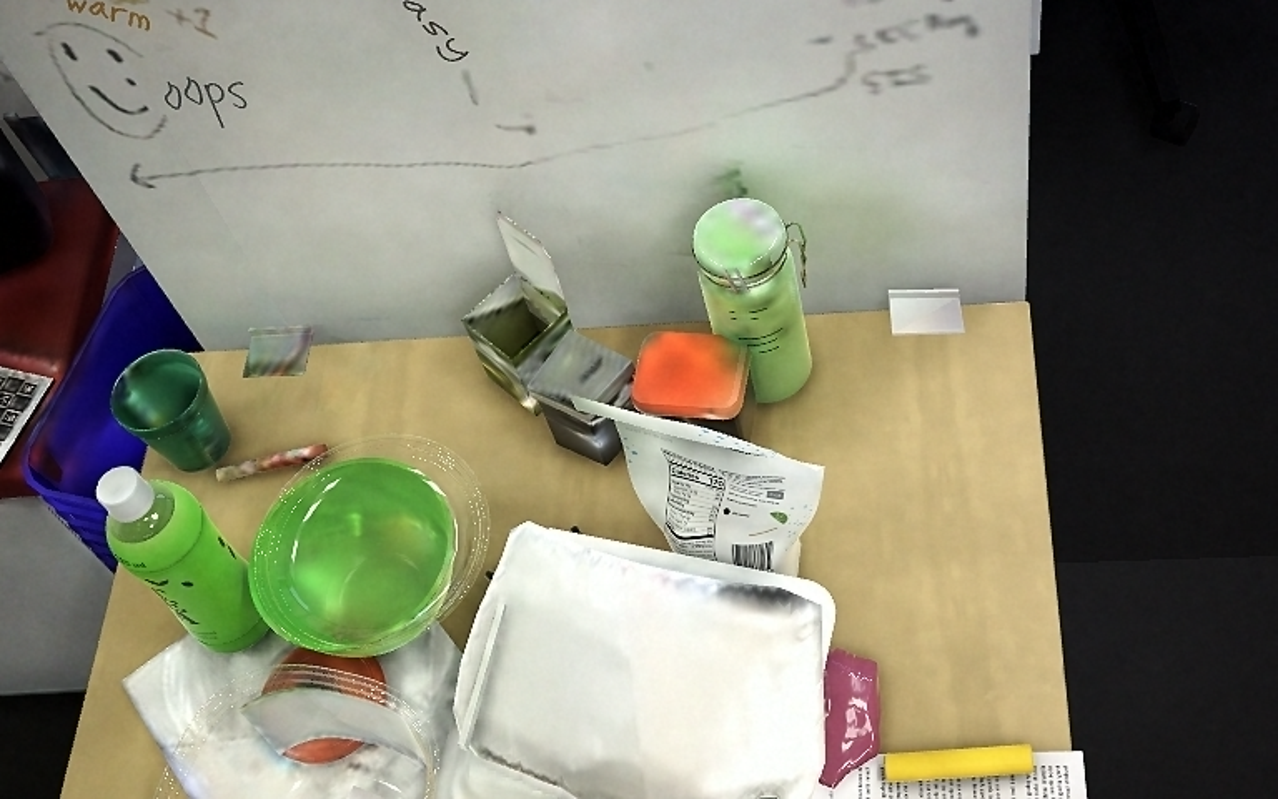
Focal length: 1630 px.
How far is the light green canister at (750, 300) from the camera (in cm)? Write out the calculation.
Real size ~ 7.1 cm
Edges: (705, 302), (800, 298)
Apparent size = sqrt((800 - 705)**2 + (302 - 298)**2) = 95 px
Distance from the camera = focal length * real size / apparent size = 1630 * 7.1 / 95 = 121.8 cm
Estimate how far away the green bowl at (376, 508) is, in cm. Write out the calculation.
Real size ~ 17.3 cm
Edges: (284, 632), (459, 457)
Apparent size = sqrt((459 - 284)**2 + (632 - 457)**2) = 247 px
Distance from the camera = focal length * real size / apparent size = 1630 * 17.3 / 247 = 114.2 cm
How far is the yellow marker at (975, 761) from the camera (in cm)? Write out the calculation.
Real size ~ 9.6 cm
Edges: (885, 768), (1033, 758)
Apparent size = sqrt((1033 - 885)**2 + (768 - 758)**2) = 148 px
Distance from the camera = focal length * real size / apparent size = 1630 * 9.6 / 148 = 105.7 cm
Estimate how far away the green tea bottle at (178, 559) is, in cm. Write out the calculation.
Real size ~ 6.3 cm
Edges: (149, 589), (214, 524)
Apparent size = sqrt((214 - 149)**2 + (589 - 524)**2) = 92 px
Distance from the camera = focal length * real size / apparent size = 1630 * 6.3 / 92 = 111.6 cm
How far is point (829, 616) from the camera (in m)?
1.116
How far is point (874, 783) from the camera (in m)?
1.097
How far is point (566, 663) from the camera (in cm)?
106.2
